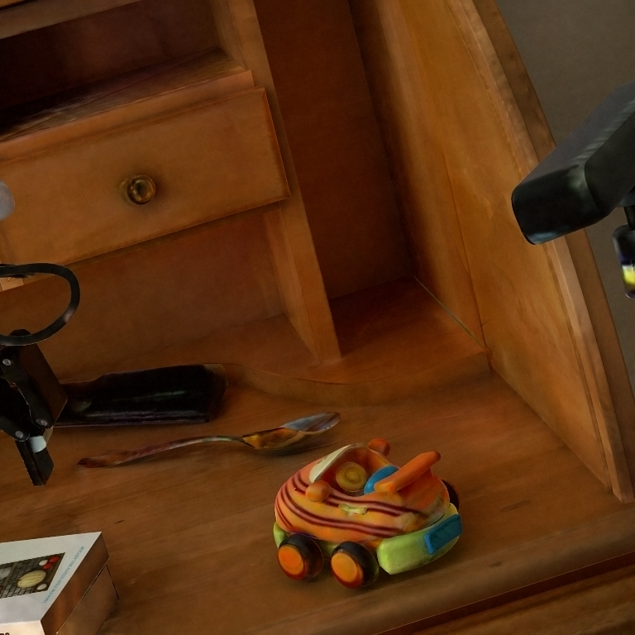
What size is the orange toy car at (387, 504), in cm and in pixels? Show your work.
True span ≈ 11.7 cm
Endpoints: (276, 544), (451, 482)
Span in pixels = √((451 - 276)² + (544 - 482)²) = 186 px
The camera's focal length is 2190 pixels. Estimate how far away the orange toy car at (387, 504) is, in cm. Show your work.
Depth = focal length · true span / span in pixels = 2190 · 11.7 / 186 = 137.8 cm
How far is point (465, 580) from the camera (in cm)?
131.5
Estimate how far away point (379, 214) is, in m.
1.768
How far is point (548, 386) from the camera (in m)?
1.447
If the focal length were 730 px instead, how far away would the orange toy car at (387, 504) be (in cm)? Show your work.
Depth = focal length · true span / span in pixels = 730 · 11.7 / 186 = 45.9 cm
